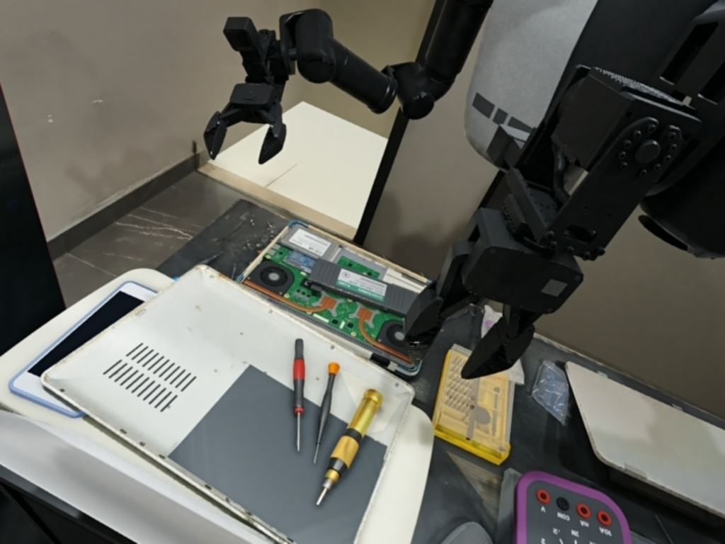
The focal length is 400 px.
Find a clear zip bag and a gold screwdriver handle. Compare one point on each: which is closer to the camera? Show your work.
Clear zip bag: at (556, 403), depth: about 68.9 cm
Gold screwdriver handle: at (367, 404), depth: about 44.5 cm
Compare the depths: 44.5 < 68.9
Closer to the camera: gold screwdriver handle
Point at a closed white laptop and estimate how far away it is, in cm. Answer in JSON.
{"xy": [686, 466], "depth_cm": 61.1}
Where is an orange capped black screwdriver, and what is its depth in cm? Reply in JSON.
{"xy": [325, 414], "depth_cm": 43.0}
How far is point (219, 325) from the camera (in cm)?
48.5
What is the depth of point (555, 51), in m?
0.583
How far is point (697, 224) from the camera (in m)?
0.254
